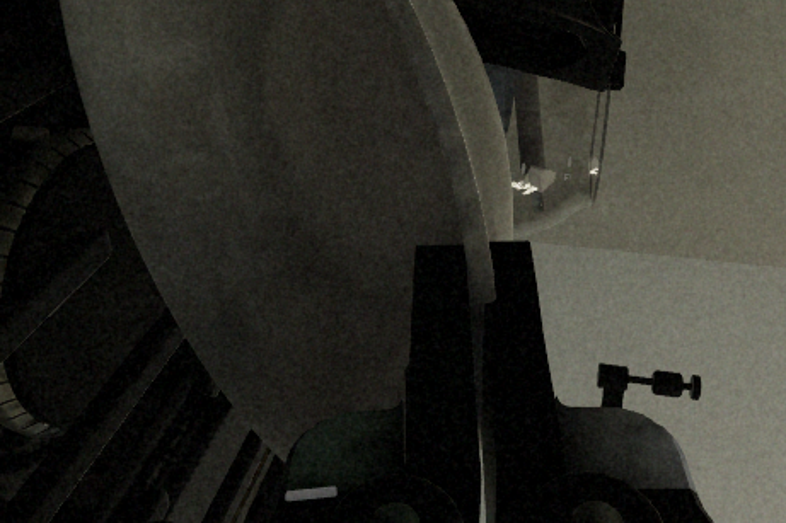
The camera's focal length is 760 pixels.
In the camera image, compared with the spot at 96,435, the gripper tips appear higher.
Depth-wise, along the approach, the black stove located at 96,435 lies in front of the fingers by 6 centimetres.
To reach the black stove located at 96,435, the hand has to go left.
